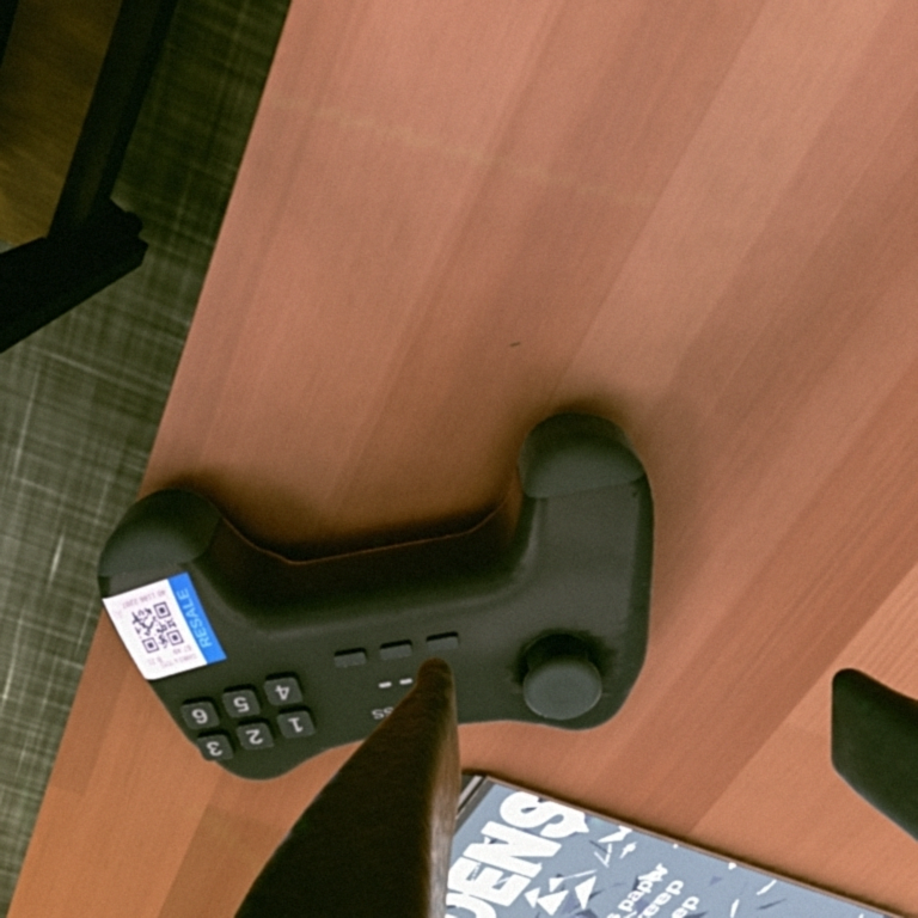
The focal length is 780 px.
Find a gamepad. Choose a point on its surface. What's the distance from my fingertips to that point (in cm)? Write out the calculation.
Where the fingertips would meet: at (645, 722), depth ≈ 14.2 cm
Gamepad: at (521, 605), depth ≈ 21.1 cm
Forward = object depth − fingertip depth = 21.1 − 14.2 = 6.9 cm
Right of the fingertips ≈ -1.7 cm
Down from the fingertips ≈ -0.8 cm
Total distance = √(forward² + right² + down²) = √(6.9² + (-1.7)² + (-0.8)²) = 7.2 cm
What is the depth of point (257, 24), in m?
0.61
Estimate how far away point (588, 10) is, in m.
0.18
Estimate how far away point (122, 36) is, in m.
0.50
